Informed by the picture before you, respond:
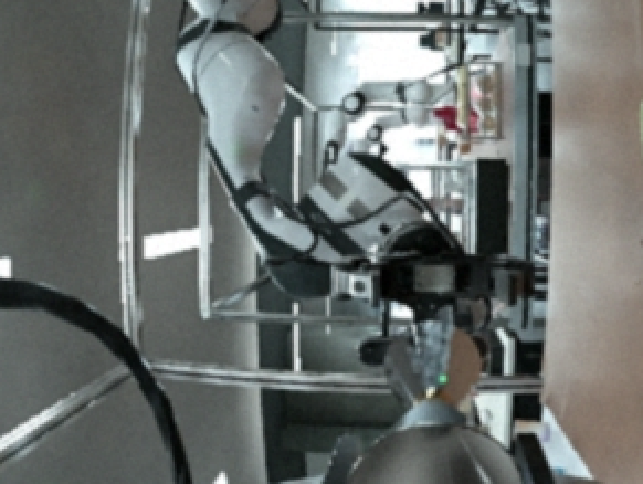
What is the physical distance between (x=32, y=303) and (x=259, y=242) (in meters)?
0.52

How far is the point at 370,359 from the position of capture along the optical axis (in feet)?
1.65

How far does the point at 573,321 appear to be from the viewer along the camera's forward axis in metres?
1.14

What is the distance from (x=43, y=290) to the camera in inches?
4.07

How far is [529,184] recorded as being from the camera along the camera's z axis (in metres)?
1.93

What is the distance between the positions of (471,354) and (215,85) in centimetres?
54.4

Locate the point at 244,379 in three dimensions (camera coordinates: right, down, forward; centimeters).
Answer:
(-21.9, 37.3, 151.6)

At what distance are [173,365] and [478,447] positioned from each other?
58.66 inches

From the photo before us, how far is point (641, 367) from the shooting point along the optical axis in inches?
29.44

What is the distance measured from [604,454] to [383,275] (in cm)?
75.0

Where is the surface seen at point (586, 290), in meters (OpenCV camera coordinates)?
(0.532, 0.105, 1.049)

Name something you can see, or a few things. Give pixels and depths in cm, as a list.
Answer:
- silver metal jigger (454,465): 17.5 cm

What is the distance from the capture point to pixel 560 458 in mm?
1213

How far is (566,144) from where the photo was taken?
1204 mm

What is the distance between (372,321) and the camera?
2077mm
